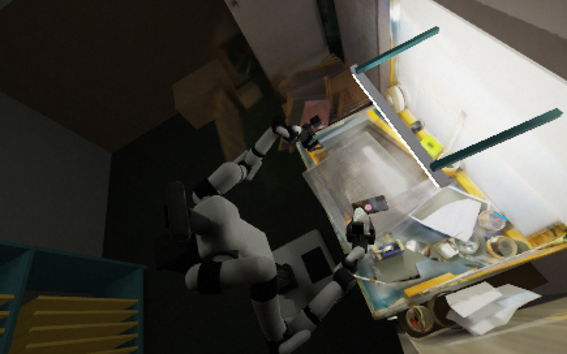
Out of the white sheets near (x=497, y=307) and the spot at (x=437, y=250), closest to the camera is the white sheets near (x=497, y=307).
Along the viewing axis, the translucent grey sheet near (x=373, y=173) lies beyond the white paper sheet near (x=445, y=219) by 0.215 meters.
Behind the spot at (x=179, y=204), at a greater camera distance, sits the spot at (x=494, y=237), by 0.218 meters.
